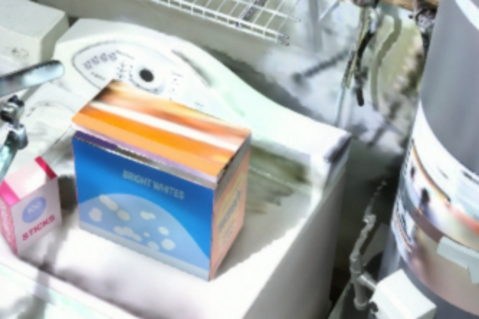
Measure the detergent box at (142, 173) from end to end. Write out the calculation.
Physical span ≈ 35.0 cm
Endpoints: (72, 147), (244, 211)
Apparent span = √((244 - 72)² + (211 - 147)²) = 184 px
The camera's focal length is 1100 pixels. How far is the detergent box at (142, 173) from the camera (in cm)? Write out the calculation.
Depth = focal length × physical span / apparent span = 1100 × 35.0 / 184 = 209.2 cm
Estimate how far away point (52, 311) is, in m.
2.03
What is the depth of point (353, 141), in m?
2.69
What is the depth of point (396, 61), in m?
2.45
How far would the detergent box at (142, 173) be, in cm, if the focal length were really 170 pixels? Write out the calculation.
Depth = focal length × physical span / apparent span = 170 × 35.0 / 184 = 32.3 cm
